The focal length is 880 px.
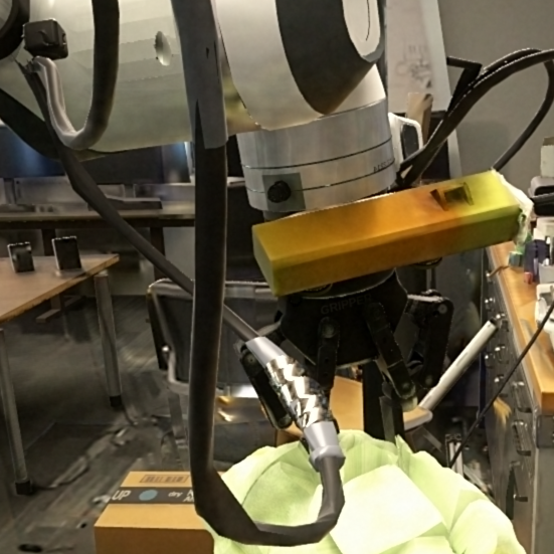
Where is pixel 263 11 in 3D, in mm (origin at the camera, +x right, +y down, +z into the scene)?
(-5, -105, 366)

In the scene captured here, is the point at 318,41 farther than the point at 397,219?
No

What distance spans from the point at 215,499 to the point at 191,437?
0.082ft

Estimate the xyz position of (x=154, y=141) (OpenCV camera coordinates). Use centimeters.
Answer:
(-5.7, -6.3, 42.6)

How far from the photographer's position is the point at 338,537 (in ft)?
1.636

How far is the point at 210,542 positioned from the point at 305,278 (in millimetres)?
955

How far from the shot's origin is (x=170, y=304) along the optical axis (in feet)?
7.233

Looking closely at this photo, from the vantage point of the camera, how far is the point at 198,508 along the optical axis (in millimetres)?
197

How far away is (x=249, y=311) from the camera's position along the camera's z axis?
2130 mm

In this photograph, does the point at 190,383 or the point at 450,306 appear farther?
the point at 450,306

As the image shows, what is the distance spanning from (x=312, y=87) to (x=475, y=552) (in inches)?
11.18

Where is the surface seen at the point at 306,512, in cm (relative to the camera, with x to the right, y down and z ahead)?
(1.8, 14.8, 54.3)

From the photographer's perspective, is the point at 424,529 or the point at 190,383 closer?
the point at 190,383

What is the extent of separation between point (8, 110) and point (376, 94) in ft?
0.631

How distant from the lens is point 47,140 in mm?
424

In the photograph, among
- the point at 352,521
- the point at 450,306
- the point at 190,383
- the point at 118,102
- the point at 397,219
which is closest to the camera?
the point at 190,383

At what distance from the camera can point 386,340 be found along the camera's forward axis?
533 mm

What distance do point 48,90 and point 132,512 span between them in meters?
1.142

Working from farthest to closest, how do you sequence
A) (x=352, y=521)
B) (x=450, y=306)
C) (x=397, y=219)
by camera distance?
(x=450, y=306), (x=352, y=521), (x=397, y=219)

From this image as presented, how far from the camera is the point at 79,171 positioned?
350 mm

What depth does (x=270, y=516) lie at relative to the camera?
1.862 ft

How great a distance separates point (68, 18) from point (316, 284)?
161mm

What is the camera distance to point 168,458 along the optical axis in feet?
7.835
